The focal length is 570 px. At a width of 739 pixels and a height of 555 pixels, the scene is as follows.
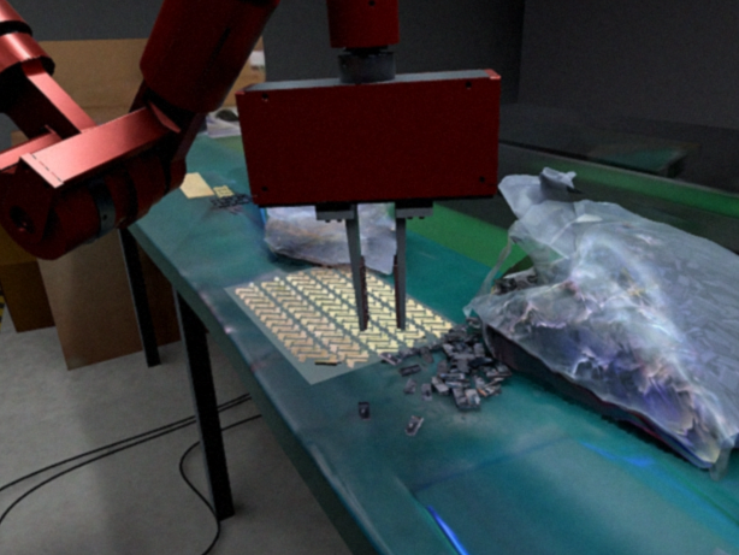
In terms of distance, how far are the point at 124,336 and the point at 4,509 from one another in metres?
0.70

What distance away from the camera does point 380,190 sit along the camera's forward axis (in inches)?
14.83

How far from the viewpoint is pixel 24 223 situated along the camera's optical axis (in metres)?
0.37

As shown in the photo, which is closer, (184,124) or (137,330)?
(184,124)

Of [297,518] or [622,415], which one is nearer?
[622,415]

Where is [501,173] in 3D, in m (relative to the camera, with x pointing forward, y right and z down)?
(1.299, 0.300, -0.235)

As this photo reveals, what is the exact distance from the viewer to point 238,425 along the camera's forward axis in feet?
5.28

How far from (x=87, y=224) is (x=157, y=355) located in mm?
1641

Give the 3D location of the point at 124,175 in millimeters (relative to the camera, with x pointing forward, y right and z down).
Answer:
(396, -169, -70)

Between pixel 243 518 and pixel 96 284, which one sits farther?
pixel 96 284

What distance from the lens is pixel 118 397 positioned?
1.75m

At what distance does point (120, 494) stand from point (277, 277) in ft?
3.16

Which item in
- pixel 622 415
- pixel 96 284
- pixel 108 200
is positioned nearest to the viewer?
pixel 108 200

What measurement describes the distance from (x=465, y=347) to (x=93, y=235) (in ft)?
1.08

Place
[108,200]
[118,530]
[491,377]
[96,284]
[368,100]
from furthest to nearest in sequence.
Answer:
[96,284], [118,530], [491,377], [108,200], [368,100]

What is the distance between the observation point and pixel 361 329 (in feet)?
1.43

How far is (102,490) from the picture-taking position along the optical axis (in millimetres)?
1392

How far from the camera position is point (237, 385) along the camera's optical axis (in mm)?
1791

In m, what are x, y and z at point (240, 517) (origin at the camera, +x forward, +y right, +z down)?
(1.302, -0.294, 0.544)

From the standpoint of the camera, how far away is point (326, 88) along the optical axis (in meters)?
0.35

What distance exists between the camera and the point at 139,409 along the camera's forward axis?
169.0 centimetres

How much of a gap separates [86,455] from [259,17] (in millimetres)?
1488

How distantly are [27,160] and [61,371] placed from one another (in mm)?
1804
